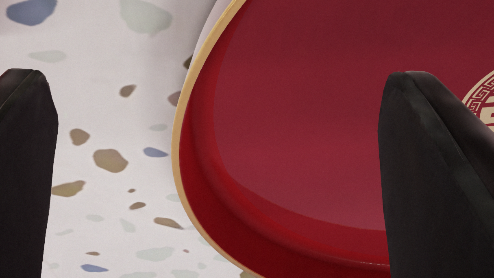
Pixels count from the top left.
> How far is it, along the gripper's heading, from the fingertips to the point at column 419, row 57? A rough figure will do.
~12 cm
> Follow the gripper's pointing line: does it get within 5 cm of the point at column 419, row 57? Write 1 for yes and 0 for no.
0
> Tell me how far the end effector's fingertips are from the point at column 158, row 192. A rough figure will do.
~20 cm
